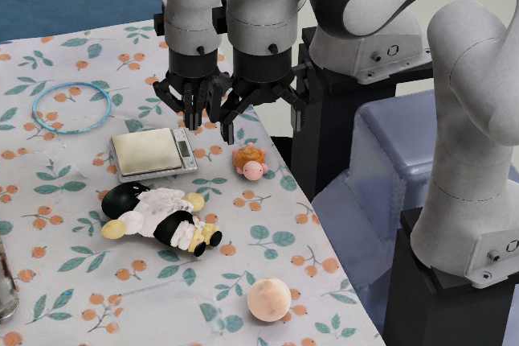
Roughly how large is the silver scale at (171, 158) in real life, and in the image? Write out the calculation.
Actual size ≈ 12.8 cm
Edges: (114, 159), (191, 147)
Apparent size = √((191 - 114)² + (159 - 147)²) = 78 px
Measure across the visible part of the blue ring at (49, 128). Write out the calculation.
Actual size ≈ 13.4 cm
Edges: (32, 108), (111, 108)
Apparent size = 111 - 32 = 79 px
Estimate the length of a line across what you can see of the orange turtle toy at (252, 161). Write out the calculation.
Actual size ≈ 5.4 cm
Edges: (232, 163), (265, 160)
Apparent size = √((265 - 232)² + (163 - 160)²) = 33 px
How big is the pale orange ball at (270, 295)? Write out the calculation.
Actual size ≈ 6.2 cm
Edges: (259, 318), (279, 279)
Apparent size = √((279 - 259)² + (318 - 279)²) = 44 px
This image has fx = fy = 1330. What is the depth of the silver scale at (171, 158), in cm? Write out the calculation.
Distance from the camera = focal length · actual size / apparent size = 1330 · 12.8 / 78 = 218.3 cm
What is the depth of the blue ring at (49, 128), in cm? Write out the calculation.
Distance from the camera = focal length · actual size / apparent size = 1330 · 13.4 / 79 = 225.6 cm
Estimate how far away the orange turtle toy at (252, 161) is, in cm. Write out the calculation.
Distance from the camera = focal length · actual size / apparent size = 1330 · 5.4 / 33 = 217.6 cm
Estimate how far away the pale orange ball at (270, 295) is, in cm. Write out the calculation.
Distance from the camera = focal length · actual size / apparent size = 1330 · 6.2 / 44 = 187.4 cm
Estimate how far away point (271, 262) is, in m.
2.007
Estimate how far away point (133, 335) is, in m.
1.883
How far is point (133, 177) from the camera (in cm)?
213.0
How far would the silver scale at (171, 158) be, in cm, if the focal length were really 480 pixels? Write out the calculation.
Distance from the camera = focal length · actual size / apparent size = 480 · 12.8 / 78 = 78.8 cm
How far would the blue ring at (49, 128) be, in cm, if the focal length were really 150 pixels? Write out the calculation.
Distance from the camera = focal length · actual size / apparent size = 150 · 13.4 / 79 = 25.4 cm
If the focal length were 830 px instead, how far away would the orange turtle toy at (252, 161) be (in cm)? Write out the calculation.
Distance from the camera = focal length · actual size / apparent size = 830 · 5.4 / 33 = 135.8 cm
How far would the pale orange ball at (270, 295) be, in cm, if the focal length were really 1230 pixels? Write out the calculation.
Distance from the camera = focal length · actual size / apparent size = 1230 · 6.2 / 44 = 173.3 cm
